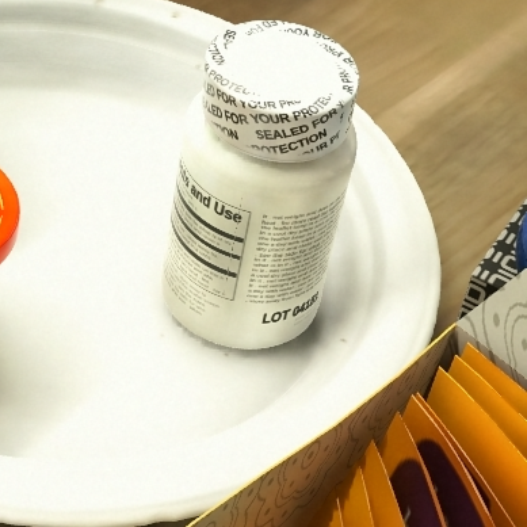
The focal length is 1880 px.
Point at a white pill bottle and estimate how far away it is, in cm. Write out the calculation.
Location: (251, 218)
Edge pixels: (170, 210), (334, 242)
Span in the image = sqrt((334 - 170)^2 + (242 - 210)^2) = 167 px
Physical span: about 4.5 cm
Distance = focal length * physical span / span in the image = 1880 * 4.5 / 167 = 50.7 cm
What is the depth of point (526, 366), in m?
0.42
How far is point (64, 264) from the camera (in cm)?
53.5
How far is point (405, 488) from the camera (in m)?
0.40
